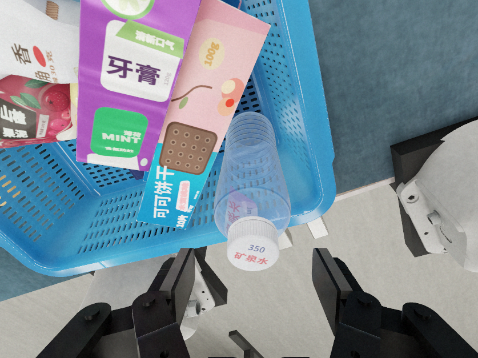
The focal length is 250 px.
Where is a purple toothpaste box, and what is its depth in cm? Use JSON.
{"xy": [127, 73], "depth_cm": 15.5}
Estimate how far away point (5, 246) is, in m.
0.264
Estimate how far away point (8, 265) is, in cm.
44.6
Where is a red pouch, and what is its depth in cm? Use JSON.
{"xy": [48, 120], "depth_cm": 21.8}
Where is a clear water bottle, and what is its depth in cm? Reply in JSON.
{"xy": [253, 173], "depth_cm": 17.7}
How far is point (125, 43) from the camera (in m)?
0.142
